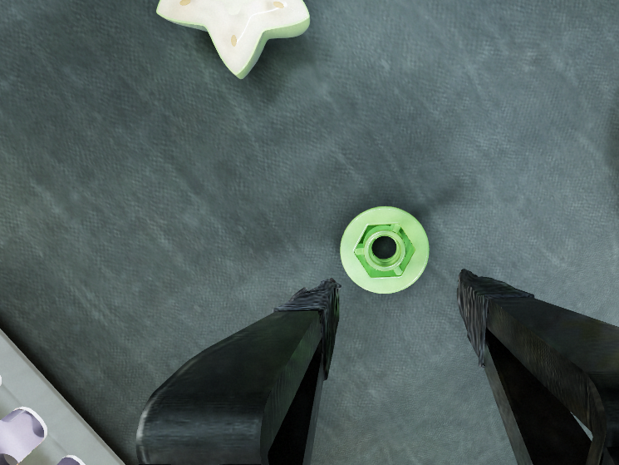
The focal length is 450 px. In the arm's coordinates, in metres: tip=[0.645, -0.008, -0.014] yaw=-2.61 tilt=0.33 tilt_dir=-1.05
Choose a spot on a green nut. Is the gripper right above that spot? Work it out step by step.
Green nut: at (407, 255)
Going straight down, the gripper lands at: (392, 261)
Error right in the picture ≈ 0.006 m
Error up in the picture ≈ 0.001 m
Picture right, in the arm's axes = (cos(yaw), sin(yaw)) = (cos(-2.61), sin(-2.61)) = (-0.862, -0.507)
Picture up, in the arm's axes = (-sin(yaw), cos(yaw)) = (0.507, -0.862)
Move = error right × picture right + error up × picture up = 0.006 × (-0.862, -0.507) + 0.001 × (0.507, -0.862) = (-0.005, -0.004) m
Target = tip + move = (0.645, -0.008) + (-0.005, -0.004) = (0.640, -0.012) m
Distance to move = √((-0.005)² + (-0.004)²) = 0.006 m
Lined up (within 0.02 m)? 0.006 < 0.02, so yes
